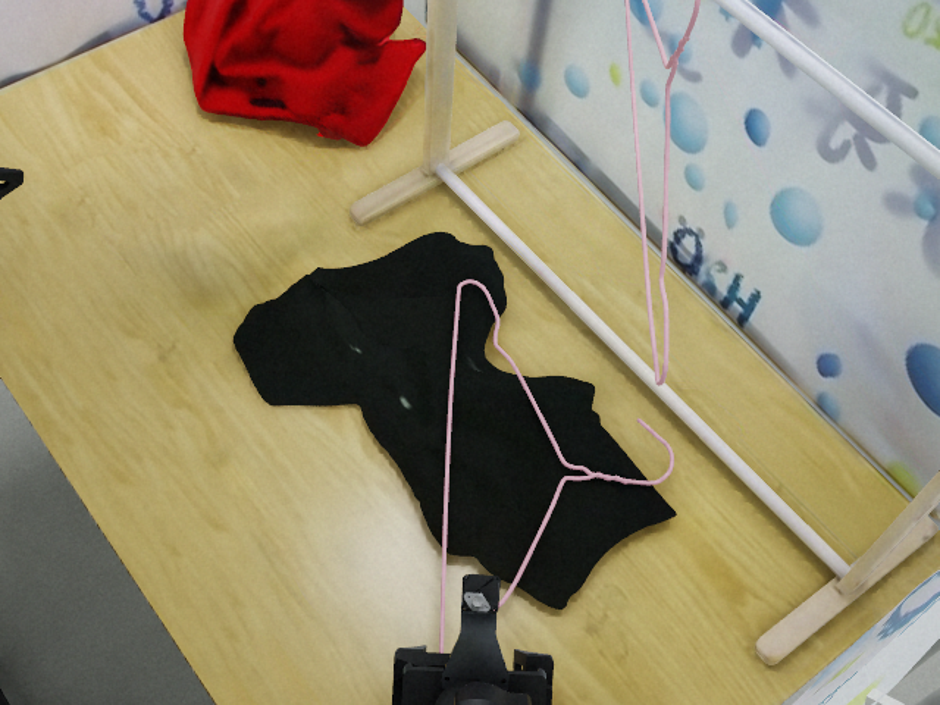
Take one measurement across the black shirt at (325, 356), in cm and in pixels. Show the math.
Real size ≈ 21.4 cm
Edge pixels: (235, 332), (449, 390)
Apparent size = √((449 - 235)² + (390 - 332)²) = 222 px
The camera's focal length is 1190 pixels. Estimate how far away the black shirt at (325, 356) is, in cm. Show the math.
Distance = focal length × real size / apparent size = 1190 × 21.4 / 222 = 114.7 cm
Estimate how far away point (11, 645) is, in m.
1.700
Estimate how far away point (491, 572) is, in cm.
101.0
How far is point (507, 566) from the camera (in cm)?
101.3
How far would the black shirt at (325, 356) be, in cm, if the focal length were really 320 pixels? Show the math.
Distance = focal length × real size / apparent size = 320 × 21.4 / 222 = 30.8 cm
